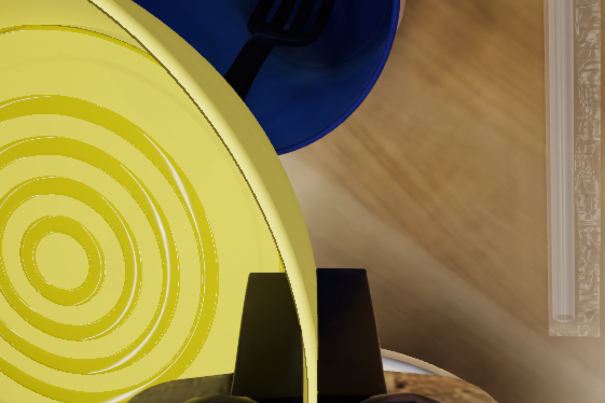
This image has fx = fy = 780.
**Which way should the end effector shift to line up with the black utensil located at column 244, row 67, left or right? Tell me briefly.**
left

**In this picture, the clear plastic strip located at column 564, row 27 is left of the gripper or right? Tell me briefly.**
Confirmed: right.

**What depth does the camera see the black utensil located at column 244, row 67 at? Tell me briefly.**
About 22.4 centimetres from the camera.

